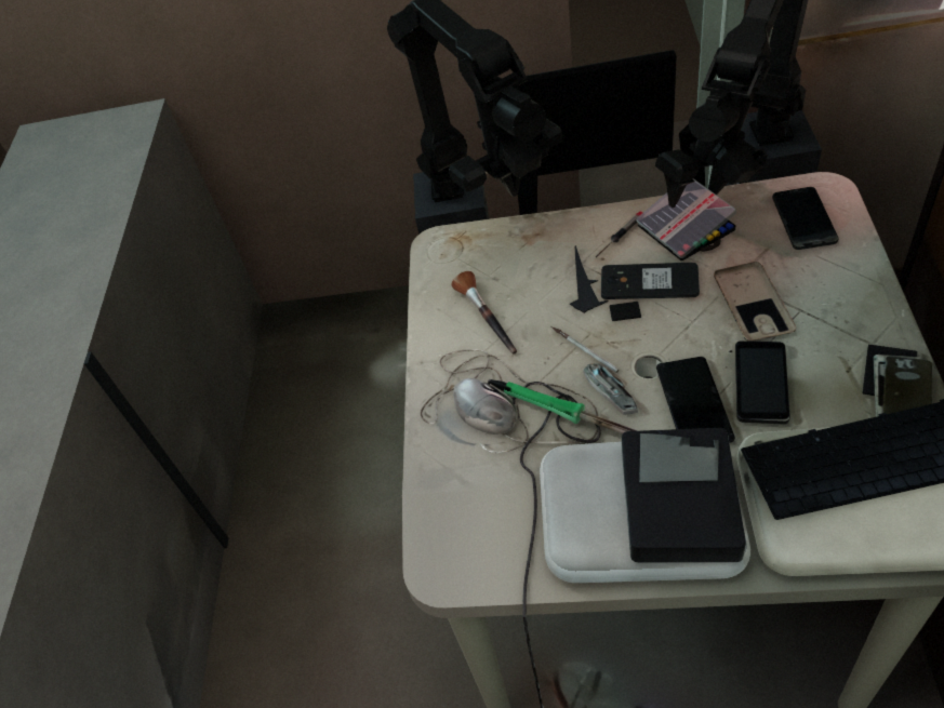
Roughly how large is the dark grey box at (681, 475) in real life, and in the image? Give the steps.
Real size ≈ 18.9 cm
Endpoints: (678, 429), (689, 561)
Size in pixels = √((689 - 678)² + (561 - 429)²) = 132 px
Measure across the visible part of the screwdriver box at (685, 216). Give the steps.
Real size ≈ 13.8 cm
Endpoints: (663, 195), (716, 247)
Size in pixels = √((716 - 663)² + (247 - 195)²) = 74 px
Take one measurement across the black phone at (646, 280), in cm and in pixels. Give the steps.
Real size ≈ 15.8 cm
Endpoints: (601, 282), (698, 279)
Size in pixels = √((698 - 601)² + (282 - 279)²) = 97 px
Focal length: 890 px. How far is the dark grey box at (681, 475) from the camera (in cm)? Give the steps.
Distance = focal length × real size / size in pixels = 890 × 18.9 / 132 = 127.4 cm
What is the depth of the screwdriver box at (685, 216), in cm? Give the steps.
Distance = focal length × real size / size in pixels = 890 × 13.8 / 74 = 166.0 cm
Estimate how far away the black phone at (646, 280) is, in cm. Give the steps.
Distance = focal length × real size / size in pixels = 890 × 15.8 / 97 = 145.0 cm
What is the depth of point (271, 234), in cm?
252.2
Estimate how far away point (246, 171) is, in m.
2.35
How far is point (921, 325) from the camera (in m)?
1.57
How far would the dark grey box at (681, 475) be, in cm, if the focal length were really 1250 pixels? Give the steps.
Distance = focal length × real size / size in pixels = 1250 × 18.9 / 132 = 179.0 cm
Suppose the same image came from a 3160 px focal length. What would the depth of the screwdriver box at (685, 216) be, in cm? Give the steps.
Distance = focal length × real size / size in pixels = 3160 × 13.8 / 74 = 589.3 cm
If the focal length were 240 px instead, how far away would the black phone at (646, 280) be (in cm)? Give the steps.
Distance = focal length × real size / size in pixels = 240 × 15.8 / 97 = 39.1 cm
